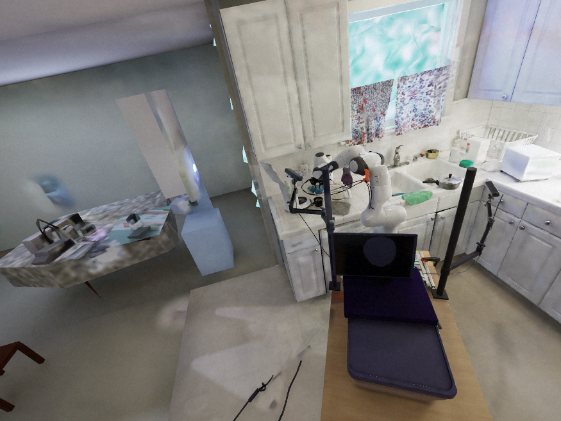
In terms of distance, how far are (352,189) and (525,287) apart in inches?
58.82

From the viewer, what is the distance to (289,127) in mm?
1646

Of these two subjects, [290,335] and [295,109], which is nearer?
[295,109]

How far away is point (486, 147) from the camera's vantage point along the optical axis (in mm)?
1973

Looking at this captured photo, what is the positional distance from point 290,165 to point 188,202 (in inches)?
50.20

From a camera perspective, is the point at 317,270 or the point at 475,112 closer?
the point at 317,270

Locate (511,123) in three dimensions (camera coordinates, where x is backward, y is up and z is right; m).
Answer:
(-2.109, 0.814, 2.131)

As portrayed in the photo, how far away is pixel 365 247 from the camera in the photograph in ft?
3.622

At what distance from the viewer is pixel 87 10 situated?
1.261 m

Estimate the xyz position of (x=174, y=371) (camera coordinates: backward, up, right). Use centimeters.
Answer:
(-194.6, -132.6, -88.9)

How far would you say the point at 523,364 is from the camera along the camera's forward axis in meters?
1.578

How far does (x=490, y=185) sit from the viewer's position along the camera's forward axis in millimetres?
1431

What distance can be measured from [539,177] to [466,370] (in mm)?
1576

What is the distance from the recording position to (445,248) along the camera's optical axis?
7.153ft

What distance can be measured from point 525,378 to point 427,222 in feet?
3.679

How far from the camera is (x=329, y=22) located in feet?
4.474

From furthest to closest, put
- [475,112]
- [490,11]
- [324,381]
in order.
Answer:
[475,112], [490,11], [324,381]
